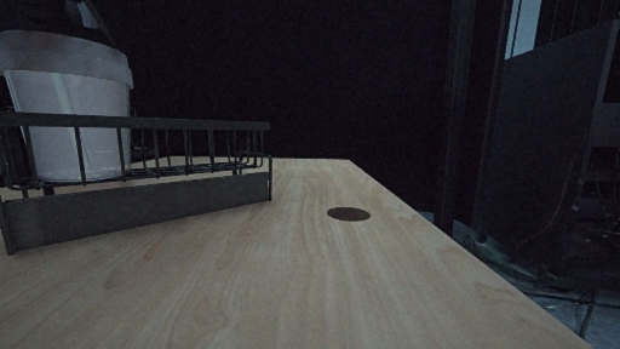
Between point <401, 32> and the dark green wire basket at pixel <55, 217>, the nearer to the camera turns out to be the dark green wire basket at pixel <55, 217>.
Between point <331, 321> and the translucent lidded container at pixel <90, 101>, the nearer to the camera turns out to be point <331, 321>.
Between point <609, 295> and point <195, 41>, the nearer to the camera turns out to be point <609, 295>.
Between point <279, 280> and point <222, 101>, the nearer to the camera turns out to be point <279, 280>.
